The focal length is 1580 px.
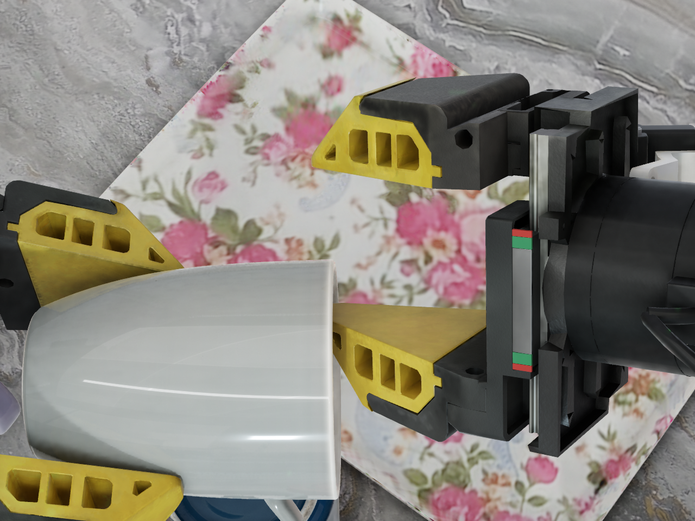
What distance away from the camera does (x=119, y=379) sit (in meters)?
0.503

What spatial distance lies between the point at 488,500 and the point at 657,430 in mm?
88

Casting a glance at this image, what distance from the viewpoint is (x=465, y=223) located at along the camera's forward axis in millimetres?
809

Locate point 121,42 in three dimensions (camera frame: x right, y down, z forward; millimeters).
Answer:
(-123, -118, 855)

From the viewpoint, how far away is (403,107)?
472 millimetres

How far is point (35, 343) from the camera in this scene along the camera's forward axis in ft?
1.693

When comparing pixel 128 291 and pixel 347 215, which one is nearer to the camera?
pixel 128 291

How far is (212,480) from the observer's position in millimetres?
513

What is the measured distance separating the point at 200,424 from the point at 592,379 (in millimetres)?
124

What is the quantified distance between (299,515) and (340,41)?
1.218 feet

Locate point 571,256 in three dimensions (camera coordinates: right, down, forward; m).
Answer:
(0.065, -0.001, 0.456)

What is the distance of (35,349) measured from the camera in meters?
0.515

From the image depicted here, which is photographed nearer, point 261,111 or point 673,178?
point 673,178

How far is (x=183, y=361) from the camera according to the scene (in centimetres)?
50.0

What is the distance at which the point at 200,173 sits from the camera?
2.677 feet

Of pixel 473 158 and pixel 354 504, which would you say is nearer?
pixel 473 158

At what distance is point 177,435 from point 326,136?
0.350ft
